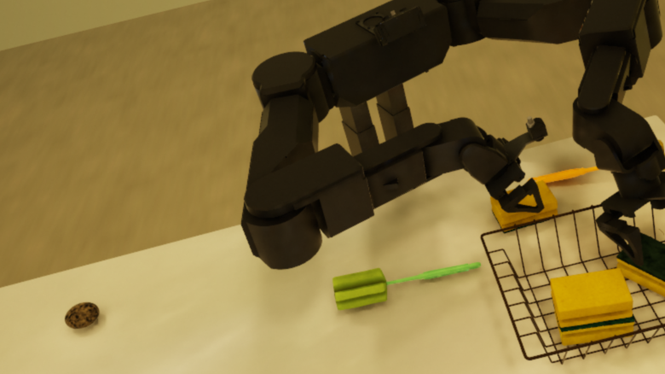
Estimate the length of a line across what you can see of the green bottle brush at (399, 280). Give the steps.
True size ≈ 24.6 cm
Endpoints: (334, 294), (480, 264)
Size in the image = √((480 − 334)² + (294 − 264)²) = 149 px
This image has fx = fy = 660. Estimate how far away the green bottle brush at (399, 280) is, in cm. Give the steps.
Distance = focal length × true size / size in the image = 660 × 24.6 / 149 = 109.0 cm
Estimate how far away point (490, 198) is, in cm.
119.0
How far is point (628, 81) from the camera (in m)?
1.00
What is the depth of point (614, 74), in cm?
96.3
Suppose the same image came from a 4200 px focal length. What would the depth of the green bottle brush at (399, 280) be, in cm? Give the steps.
Distance = focal length × true size / size in the image = 4200 × 24.6 / 149 = 693.4 cm
